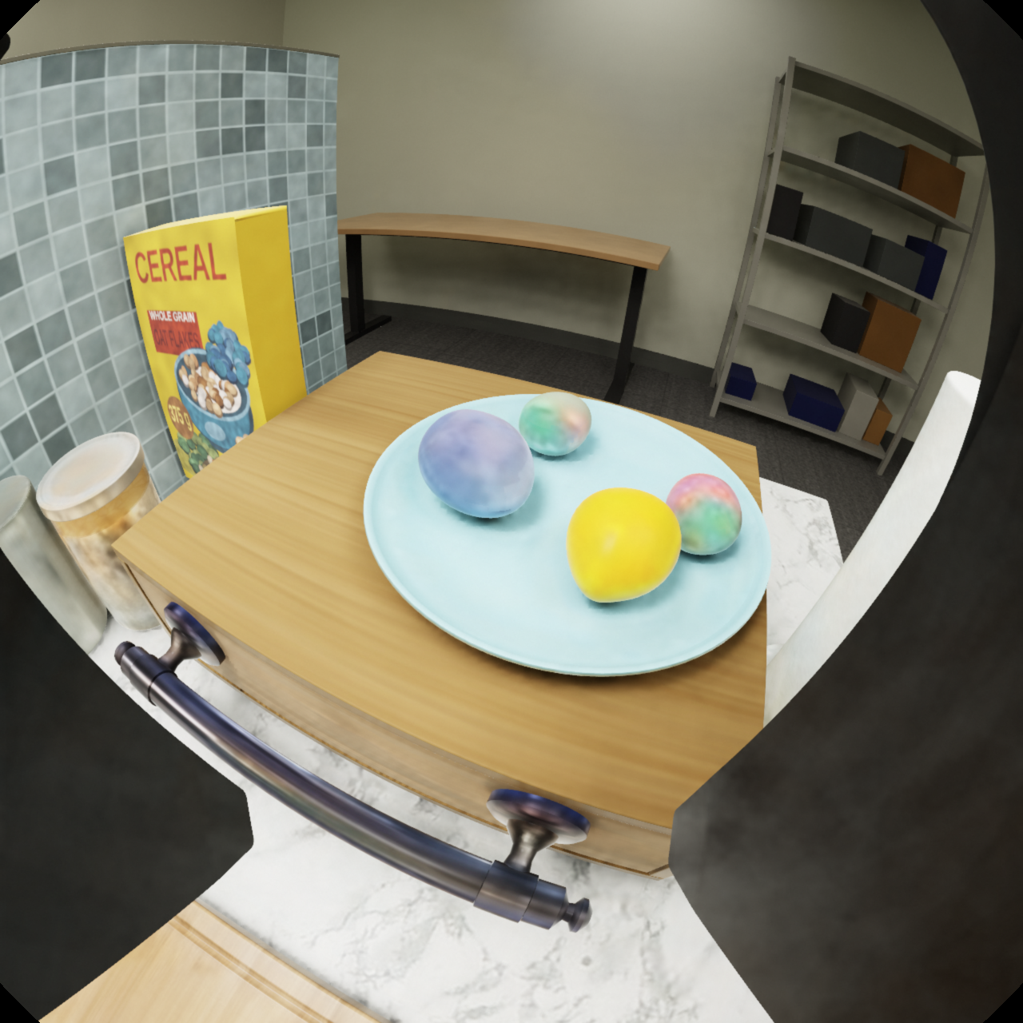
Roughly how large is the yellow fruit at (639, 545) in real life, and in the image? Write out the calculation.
True size ≈ 5.7 cm
Opposite edges: (565, 545), (680, 545)
Apparent size = 680 - 565 = 115 px
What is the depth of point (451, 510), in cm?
29.1
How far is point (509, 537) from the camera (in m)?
0.277
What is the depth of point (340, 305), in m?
0.665
